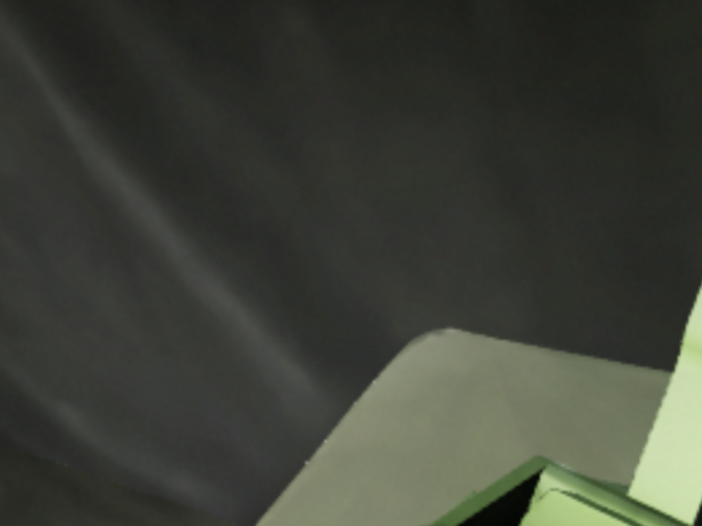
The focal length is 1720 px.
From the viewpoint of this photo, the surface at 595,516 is 36.7 centimeters away.
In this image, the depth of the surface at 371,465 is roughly 97.2 centimeters.
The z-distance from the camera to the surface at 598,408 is 95.5 centimeters.
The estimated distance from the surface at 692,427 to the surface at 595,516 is 2.9 centimeters.
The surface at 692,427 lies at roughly 36.6 centimeters from the camera.
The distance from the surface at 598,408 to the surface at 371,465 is 13.3 centimeters.
